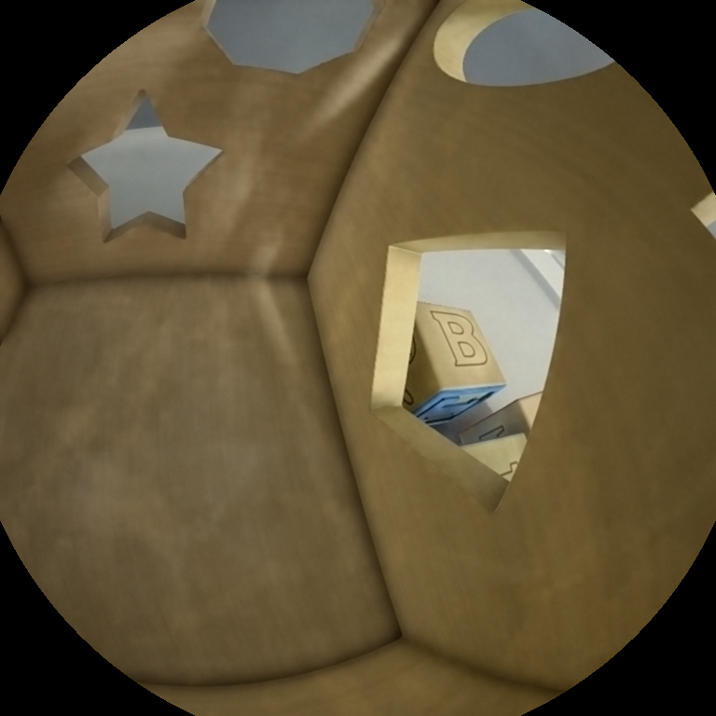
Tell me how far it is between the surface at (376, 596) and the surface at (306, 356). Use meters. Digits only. 0.070
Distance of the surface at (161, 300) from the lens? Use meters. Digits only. 0.069
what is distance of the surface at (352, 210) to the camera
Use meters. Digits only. 0.064
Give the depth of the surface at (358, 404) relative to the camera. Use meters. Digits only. 0.063
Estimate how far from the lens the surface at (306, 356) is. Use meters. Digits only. 0.080
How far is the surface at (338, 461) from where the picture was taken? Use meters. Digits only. 0.067
